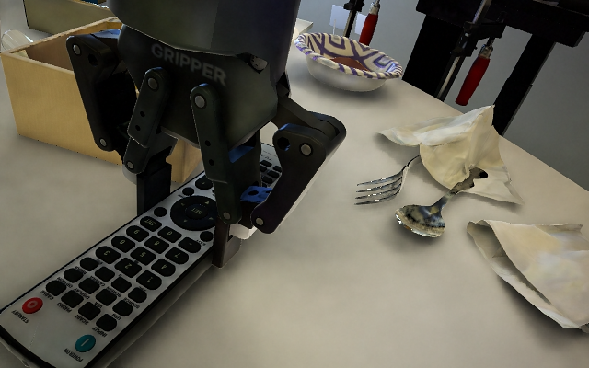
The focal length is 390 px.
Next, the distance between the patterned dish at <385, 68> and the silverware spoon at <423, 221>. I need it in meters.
approx. 0.309 m
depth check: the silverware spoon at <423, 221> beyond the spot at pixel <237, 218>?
yes
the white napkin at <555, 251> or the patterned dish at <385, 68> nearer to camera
the white napkin
